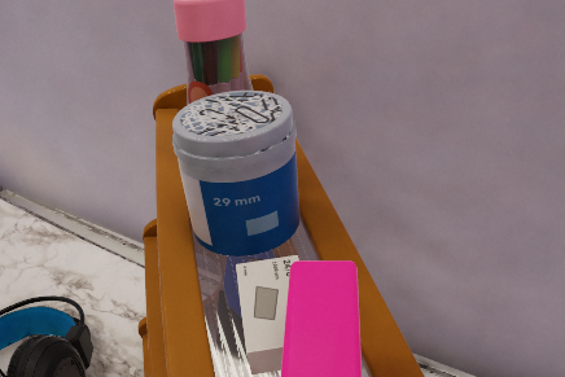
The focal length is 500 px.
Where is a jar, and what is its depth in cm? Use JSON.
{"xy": [231, 209], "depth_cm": 24.1}
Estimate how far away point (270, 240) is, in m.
0.261
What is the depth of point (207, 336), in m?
0.223
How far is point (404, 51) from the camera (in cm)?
36.8
